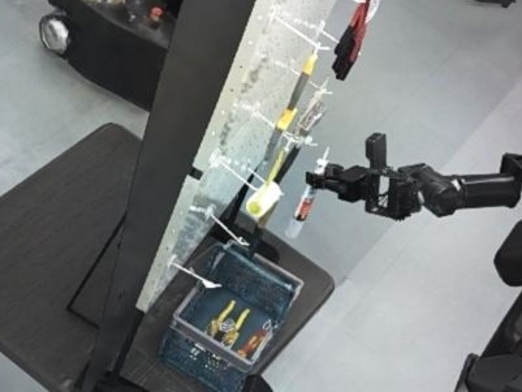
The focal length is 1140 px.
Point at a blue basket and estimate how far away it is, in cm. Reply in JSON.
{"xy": [184, 318], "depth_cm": 259.1}
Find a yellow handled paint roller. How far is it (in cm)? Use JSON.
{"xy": [255, 210], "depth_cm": 223.0}
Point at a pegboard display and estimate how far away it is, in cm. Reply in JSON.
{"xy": [228, 81], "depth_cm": 186.1}
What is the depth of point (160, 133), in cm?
193.7
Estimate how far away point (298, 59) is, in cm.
234.4
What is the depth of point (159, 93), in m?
1.806
